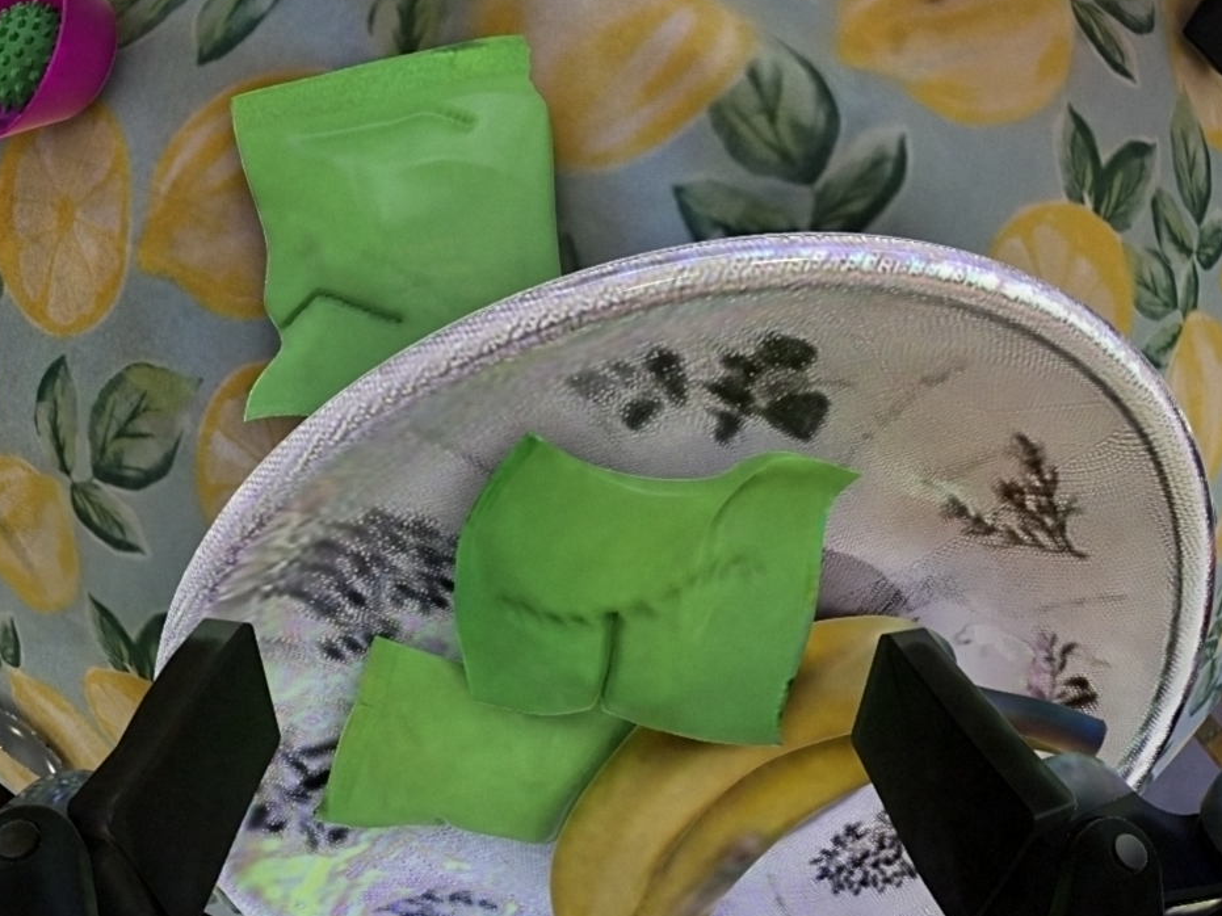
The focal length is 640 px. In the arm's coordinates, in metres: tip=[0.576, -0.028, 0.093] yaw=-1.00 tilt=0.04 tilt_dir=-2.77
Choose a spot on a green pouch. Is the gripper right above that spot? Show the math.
Green pouch: at (722, 660)
Going straight down, the gripper lands at: (565, 529)
Gap right in the image ≈ 0.034 m
Gap up in the image ≈ -0.027 m
Image right, in the arm's axes = (cos(yaw), sin(yaw)) = (cos(-1.00), sin(-1.00)) = (0.540, -0.841)
Image up, in the arm's axes = (-sin(yaw), cos(yaw)) = (0.841, 0.540)
Move = gap right × image right + gap up × image up = 0.034 × (0.540, -0.841) + (-0.027) × (0.841, 0.540) = (-0.004, -0.043) m
Goal = tip + move = (0.576, -0.028) + (-0.004, -0.043) = (0.572, -0.071) m
Length of the move = √((-0.004)² + (-0.043)²) = 0.043 m
Lined up (within 0.02 m)? 0.043 ≥ 0.02, so no
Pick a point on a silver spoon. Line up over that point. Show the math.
Silver spoon: at (41, 755)
Going straight down, the gripper lands at: (565, 529)
Gap right in the image ≈ -0.272 m
Gap up in the image ≈ -0.174 m
Image right, in the arm's axes = (cos(yaw), sin(yaw)) = (cos(-1.00), sin(-1.00)) = (0.540, -0.841)
Image up, in the arm's axes = (-sin(yaw), cos(yaw)) = (0.841, 0.540)
Move = gap right × image right + gap up × image up = -0.272 × (0.540, -0.841) + (-0.174) × (0.841, 0.540) = (-0.293, 0.135) m
Goal = tip + move = (0.576, -0.028) + (-0.293, 0.135) = (0.283, 0.107) m
Length of the move = √((-0.293)² + 0.135²) = 0.323 m
Lined up before the move (within 0.02 m)? 0.323 ≥ 0.02, so no
